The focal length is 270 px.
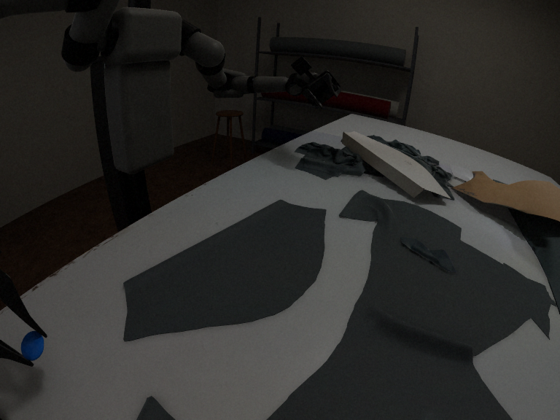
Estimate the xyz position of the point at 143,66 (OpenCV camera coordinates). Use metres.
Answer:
(-0.323, -0.339, 0.521)

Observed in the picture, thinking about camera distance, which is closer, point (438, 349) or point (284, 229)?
point (438, 349)

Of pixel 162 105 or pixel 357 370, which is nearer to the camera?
pixel 357 370

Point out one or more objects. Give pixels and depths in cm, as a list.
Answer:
- small grey fabric scrap (440, 261): 41.7 cm

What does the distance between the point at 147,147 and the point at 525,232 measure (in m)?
1.027

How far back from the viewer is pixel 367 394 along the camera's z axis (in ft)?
0.737

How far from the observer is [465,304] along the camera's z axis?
33.0cm

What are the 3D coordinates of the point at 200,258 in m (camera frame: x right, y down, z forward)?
(-0.121, 0.074, 0.397)

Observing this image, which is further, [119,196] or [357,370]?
[119,196]

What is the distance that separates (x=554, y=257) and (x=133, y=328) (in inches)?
32.72

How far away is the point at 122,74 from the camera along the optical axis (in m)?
0.483

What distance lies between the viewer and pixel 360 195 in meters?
0.618

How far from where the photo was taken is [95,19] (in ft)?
1.112

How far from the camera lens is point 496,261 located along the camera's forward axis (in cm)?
42.0

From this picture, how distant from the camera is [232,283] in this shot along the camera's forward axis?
1.178ft

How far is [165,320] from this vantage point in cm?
29.1

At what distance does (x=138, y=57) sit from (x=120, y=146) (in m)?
0.222

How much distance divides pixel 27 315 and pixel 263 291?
0.933 feet
